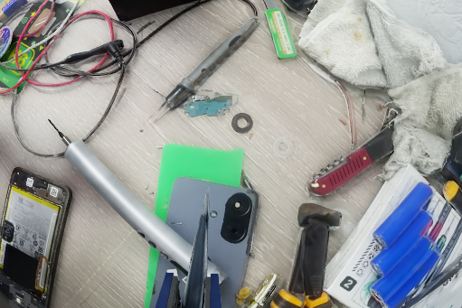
the grey test probe at [212, 56] distance (gripper tips) = 0.20 m
finger alignment to the white cloth at [416, 70] = 0.20 m right; 0.12 m up
forward TCP travel left to the white cloth at [416, 70] = 0.11 m
